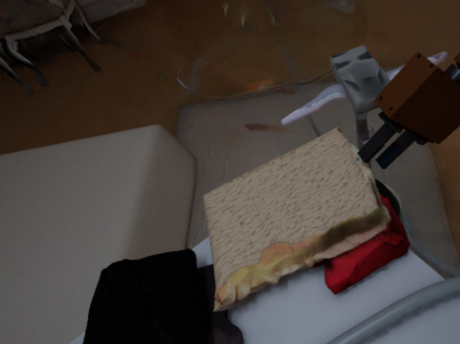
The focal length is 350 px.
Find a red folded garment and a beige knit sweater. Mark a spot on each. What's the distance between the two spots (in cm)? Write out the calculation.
Red folded garment: pixel (348, 267), depth ≈ 55.5 cm
Beige knit sweater: pixel (326, 220), depth ≈ 56.9 cm
Offset in the image plane ≈ 7.9 cm
Depth offset = 56.9 - 55.5 = 1.4 cm
Total distance = √(offset in the image plane² + depth offset²) = √(7.9² + 1.4²) = 8.0 cm
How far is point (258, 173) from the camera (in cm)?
66.6
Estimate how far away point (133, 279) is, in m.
0.580
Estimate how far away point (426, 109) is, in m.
0.509
